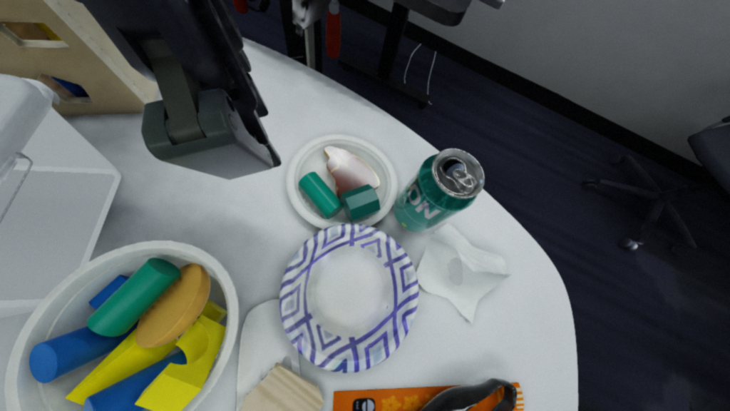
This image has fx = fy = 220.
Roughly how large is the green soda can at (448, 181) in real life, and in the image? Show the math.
Actual span: about 11.9 cm
Endpoints: (394, 213), (480, 164)
Apparent span = sqrt((480 - 394)^2 + (213 - 164)^2) = 99 px
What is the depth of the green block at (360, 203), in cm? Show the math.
Actual span: about 3.9 cm
Endpoints: (355, 189), (366, 217)
Apparent span = sqrt((366 - 355)^2 + (217 - 189)^2) = 30 px
Depth = focal length * actual span / apparent span = 220 * 3.9 / 30 = 28.6 cm
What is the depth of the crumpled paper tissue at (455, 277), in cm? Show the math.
Actual span: about 8.0 cm
Endpoints: (442, 296), (476, 247)
Apparent span = sqrt((476 - 442)^2 + (296 - 247)^2) = 60 px
Depth = focal length * actual span / apparent span = 220 * 8.0 / 60 = 29.3 cm
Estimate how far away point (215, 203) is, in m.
0.283
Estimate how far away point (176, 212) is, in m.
0.271
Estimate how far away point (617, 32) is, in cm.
119.8
